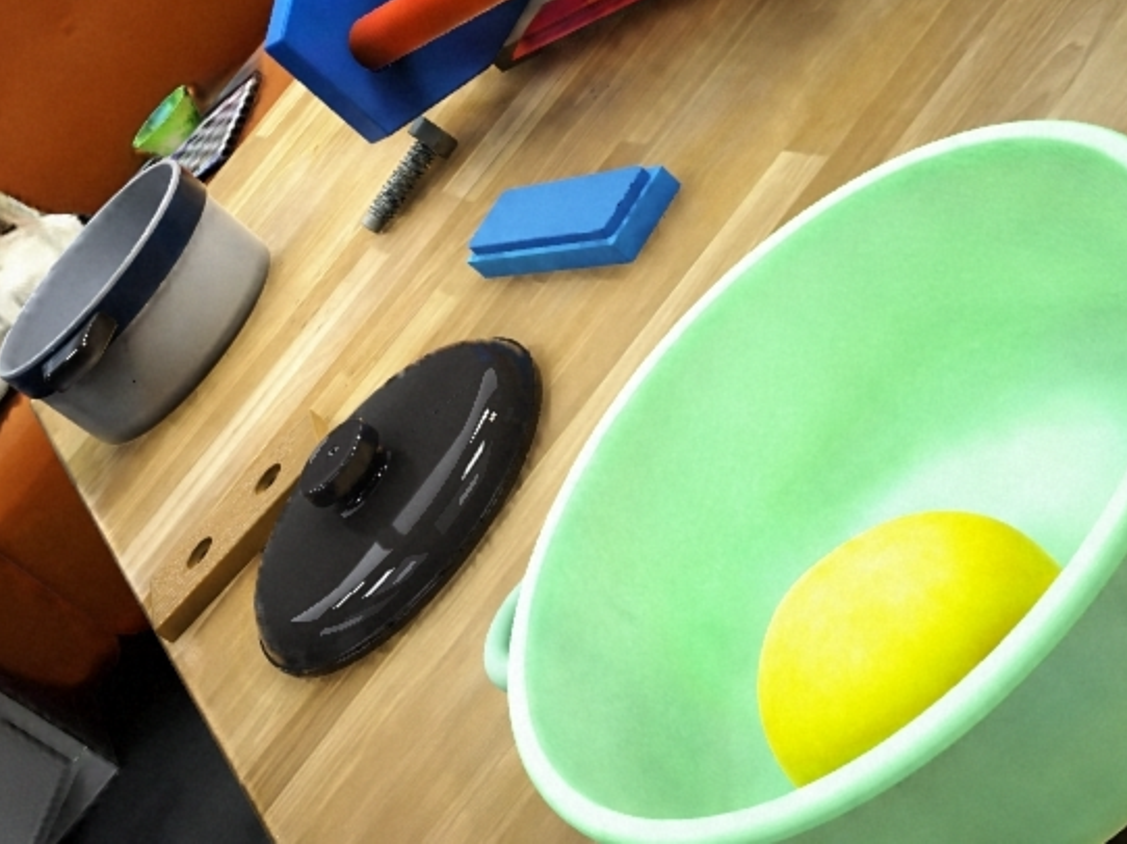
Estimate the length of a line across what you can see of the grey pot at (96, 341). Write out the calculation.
Physical size ≈ 11.6 cm
Edge pixels: (57, 411), (221, 206)
Apparent size = √((221 − 57)² + (411 − 206)²) = 263 px
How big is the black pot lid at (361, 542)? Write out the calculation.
Physical size ≈ 12.2 cm
Edge pixels: (271, 663), (513, 340)
Apparent size = √((513 − 271)² + (663 − 340)²) = 404 px
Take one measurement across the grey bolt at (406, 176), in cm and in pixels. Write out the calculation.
Physical size ≈ 5.1 cm
Edge pixels: (371, 230), (439, 127)
Apparent size = √((439 − 371)² + (230 − 127)²) = 123 px
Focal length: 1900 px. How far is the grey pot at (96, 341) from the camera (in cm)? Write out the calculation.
Distance = focal length × physical size ÷ apparent size = 1900 × 11.6 ÷ 263 = 83.8 cm
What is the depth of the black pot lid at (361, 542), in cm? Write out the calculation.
Distance = focal length × physical size ÷ apparent size = 1900 × 12.2 ÷ 404 = 57.4 cm
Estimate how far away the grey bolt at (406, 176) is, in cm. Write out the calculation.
Distance = focal length × physical size ÷ apparent size = 1900 × 5.1 ÷ 123 = 78.8 cm
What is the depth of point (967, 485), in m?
0.390
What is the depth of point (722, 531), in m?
0.412
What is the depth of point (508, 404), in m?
0.560
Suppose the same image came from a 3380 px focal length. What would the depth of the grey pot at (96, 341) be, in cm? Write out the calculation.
Distance = focal length × physical size ÷ apparent size = 3380 × 11.6 ÷ 263 = 149.1 cm
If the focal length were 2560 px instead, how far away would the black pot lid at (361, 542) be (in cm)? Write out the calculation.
Distance = focal length × physical size ÷ apparent size = 2560 × 12.2 ÷ 404 = 77.3 cm
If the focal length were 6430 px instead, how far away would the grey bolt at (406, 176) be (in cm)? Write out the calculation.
Distance = focal length × physical size ÷ apparent size = 6430 × 5.1 ÷ 123 = 266.6 cm
